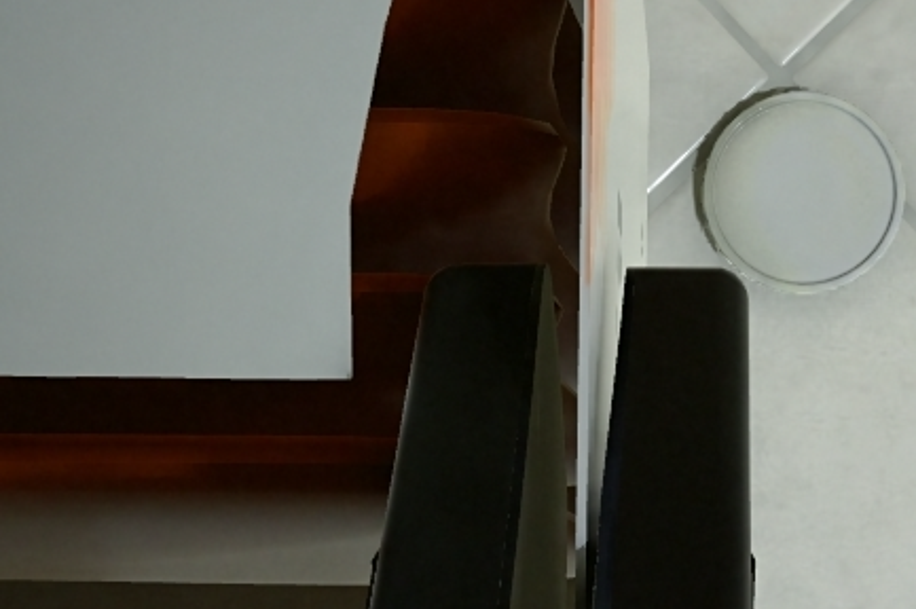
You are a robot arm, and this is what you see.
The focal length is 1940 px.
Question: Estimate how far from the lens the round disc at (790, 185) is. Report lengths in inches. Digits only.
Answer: 10.7

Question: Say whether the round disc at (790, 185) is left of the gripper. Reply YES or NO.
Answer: NO.

